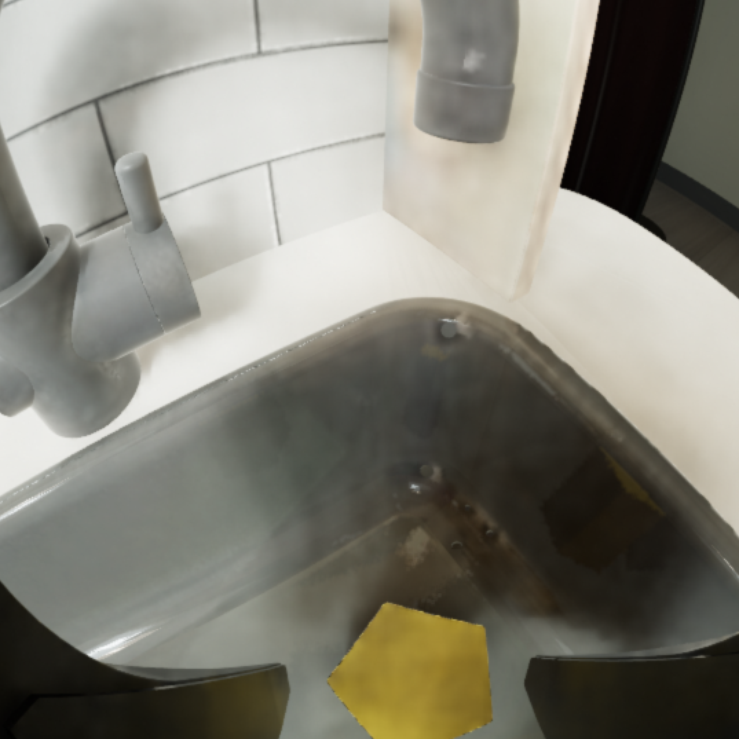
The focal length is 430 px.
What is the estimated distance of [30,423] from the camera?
10.3cm

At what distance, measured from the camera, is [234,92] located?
0.106 m

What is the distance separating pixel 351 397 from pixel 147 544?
0.077m

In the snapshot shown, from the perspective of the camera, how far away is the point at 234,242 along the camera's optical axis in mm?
143

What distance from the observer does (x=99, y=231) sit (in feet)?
0.359

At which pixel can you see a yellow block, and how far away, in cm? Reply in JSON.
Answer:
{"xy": [403, 679], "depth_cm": 8.0}

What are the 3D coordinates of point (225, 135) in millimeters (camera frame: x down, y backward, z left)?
(-72, -114, 45)

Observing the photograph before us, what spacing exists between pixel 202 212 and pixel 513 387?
11.2cm

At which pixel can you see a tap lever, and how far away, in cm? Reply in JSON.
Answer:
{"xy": [149, 238], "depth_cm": 9.0}

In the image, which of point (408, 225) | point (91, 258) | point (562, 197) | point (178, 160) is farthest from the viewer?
point (562, 197)

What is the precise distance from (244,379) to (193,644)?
95 mm

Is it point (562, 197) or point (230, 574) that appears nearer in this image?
point (230, 574)

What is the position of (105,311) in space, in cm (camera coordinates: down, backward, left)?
(-1.4, -8.6, 6.1)

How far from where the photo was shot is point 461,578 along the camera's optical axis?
133mm

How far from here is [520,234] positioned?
11.5cm

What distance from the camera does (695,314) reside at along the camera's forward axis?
0.133 m

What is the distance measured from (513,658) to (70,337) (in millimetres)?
159

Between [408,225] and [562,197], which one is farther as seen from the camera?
[562,197]

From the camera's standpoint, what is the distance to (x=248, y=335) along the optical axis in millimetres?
125
